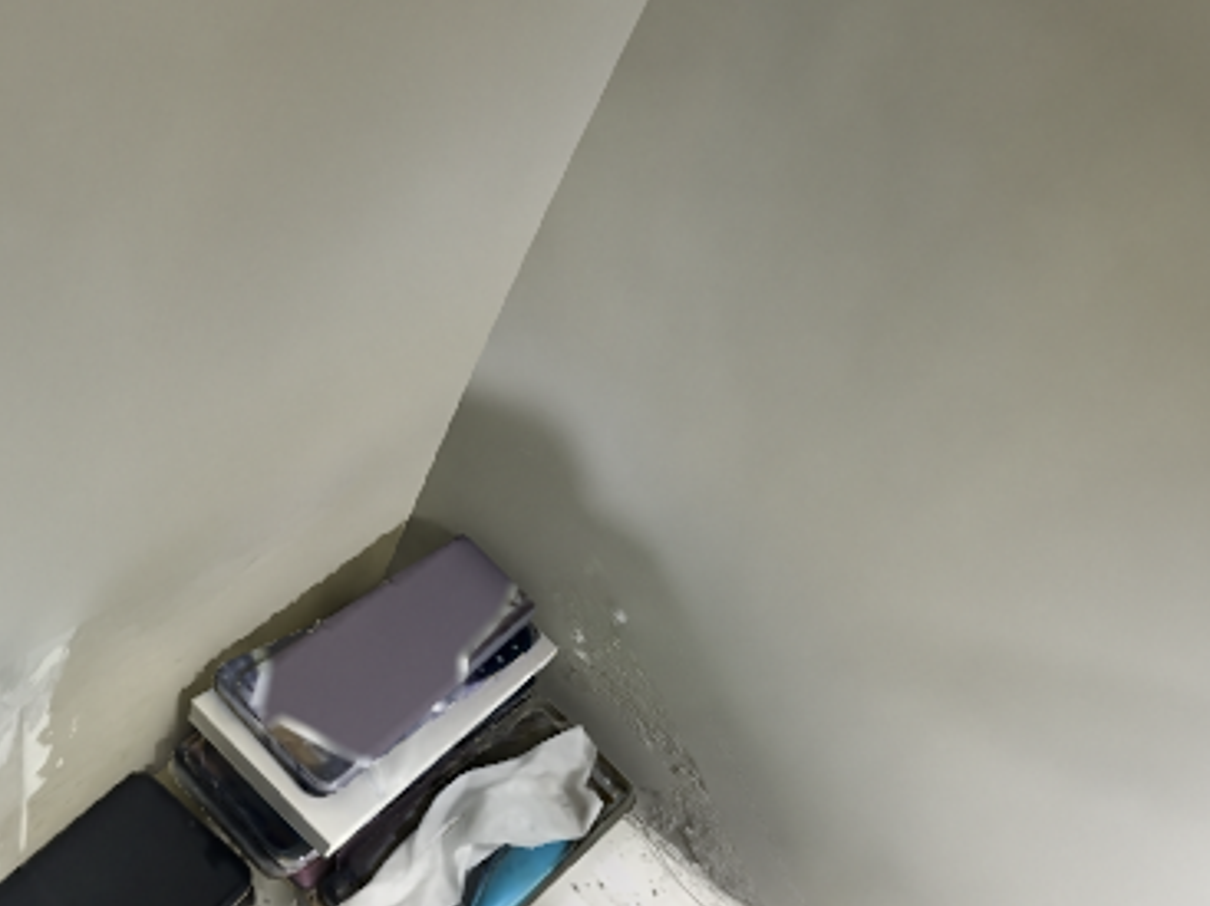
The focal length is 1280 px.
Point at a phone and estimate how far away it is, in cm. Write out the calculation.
Position in the image: (380, 653)
Endpoints: (345, 606), (435, 706)
Size in pixels = √((435 − 345)² + (706 − 606)²) = 135 px
Actual size ≈ 5.9 cm
Depth = focal length × actual size ÷ size in pixels = 1280 × 5.9 ÷ 135 = 55.9 cm
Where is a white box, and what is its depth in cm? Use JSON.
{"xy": [324, 818], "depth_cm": 48.1}
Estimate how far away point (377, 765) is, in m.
0.509
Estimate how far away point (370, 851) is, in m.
0.526
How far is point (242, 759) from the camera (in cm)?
48.5
